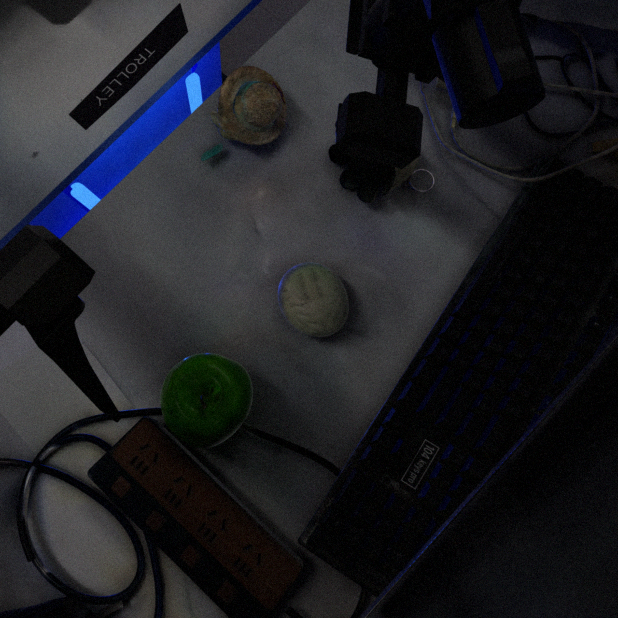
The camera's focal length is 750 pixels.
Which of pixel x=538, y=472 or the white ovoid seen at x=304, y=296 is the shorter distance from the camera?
Pixel x=538, y=472.

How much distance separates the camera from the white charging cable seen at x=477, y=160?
29.4 inches.

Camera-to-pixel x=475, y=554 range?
15.9 inches.

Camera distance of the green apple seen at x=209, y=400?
24.8 inches.

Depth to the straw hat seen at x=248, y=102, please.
27.8 inches.

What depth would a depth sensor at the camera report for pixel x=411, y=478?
25.2 inches.

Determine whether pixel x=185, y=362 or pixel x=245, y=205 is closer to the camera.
Pixel x=185, y=362.

